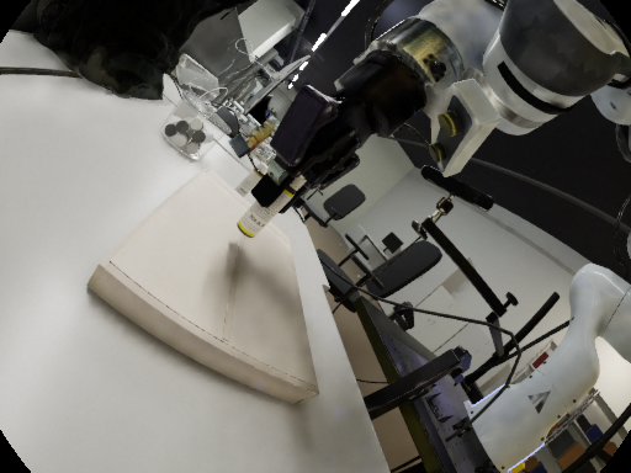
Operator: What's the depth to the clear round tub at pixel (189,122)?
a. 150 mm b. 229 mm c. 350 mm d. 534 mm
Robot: c
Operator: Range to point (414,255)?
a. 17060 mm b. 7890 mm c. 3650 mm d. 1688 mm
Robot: d
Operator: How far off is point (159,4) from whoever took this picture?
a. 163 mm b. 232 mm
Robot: b
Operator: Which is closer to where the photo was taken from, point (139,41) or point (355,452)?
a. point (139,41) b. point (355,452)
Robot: b
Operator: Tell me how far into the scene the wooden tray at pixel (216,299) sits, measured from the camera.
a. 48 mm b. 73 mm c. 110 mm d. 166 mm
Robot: d
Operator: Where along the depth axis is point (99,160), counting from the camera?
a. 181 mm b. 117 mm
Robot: a
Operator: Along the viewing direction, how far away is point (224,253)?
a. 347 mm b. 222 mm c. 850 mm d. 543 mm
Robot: b
